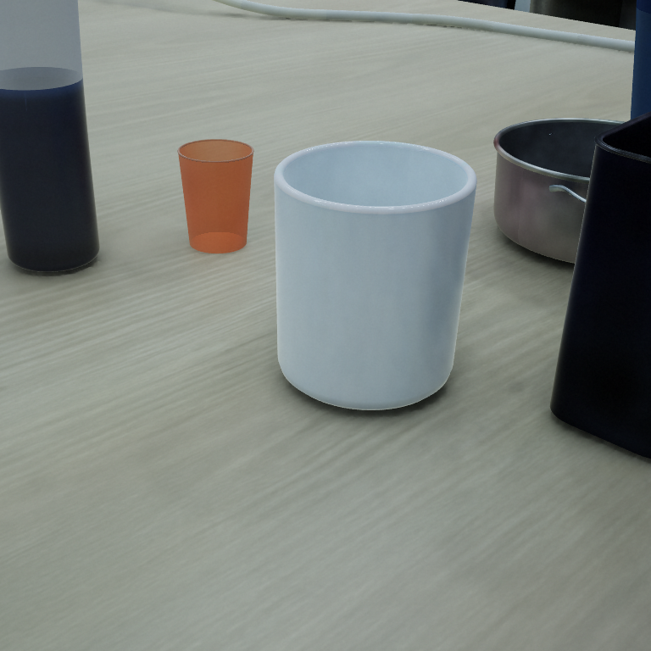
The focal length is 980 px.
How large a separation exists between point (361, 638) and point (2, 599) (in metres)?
0.107

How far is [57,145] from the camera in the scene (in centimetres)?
46.9

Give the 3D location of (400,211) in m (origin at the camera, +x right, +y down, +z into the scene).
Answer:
(0.026, -0.040, 0.344)

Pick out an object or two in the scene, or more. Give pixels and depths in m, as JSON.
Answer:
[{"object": "white mug", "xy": [342, 342], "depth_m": 0.370}, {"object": "small orange cup", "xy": [215, 164], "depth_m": 0.499}, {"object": "white power cord", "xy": [275, 11], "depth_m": 1.158}]

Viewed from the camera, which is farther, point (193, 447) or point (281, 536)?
point (193, 447)

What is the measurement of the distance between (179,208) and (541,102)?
0.388 meters

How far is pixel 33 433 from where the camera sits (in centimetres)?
37.0

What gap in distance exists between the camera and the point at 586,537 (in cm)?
32.4

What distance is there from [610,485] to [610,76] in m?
0.671

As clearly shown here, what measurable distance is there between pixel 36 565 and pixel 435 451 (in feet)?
0.485

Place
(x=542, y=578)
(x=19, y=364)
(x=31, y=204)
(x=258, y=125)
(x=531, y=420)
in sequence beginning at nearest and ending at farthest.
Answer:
(x=542, y=578) → (x=531, y=420) → (x=19, y=364) → (x=31, y=204) → (x=258, y=125)

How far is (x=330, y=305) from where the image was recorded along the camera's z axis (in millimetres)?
365

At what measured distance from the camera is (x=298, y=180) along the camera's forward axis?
39.8 centimetres

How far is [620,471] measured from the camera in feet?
1.175

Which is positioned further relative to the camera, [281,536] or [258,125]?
[258,125]

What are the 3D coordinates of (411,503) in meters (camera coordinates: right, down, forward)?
(0.030, 0.062, 0.338)

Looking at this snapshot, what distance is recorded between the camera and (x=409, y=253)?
353 millimetres

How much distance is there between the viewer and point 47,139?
46.5cm
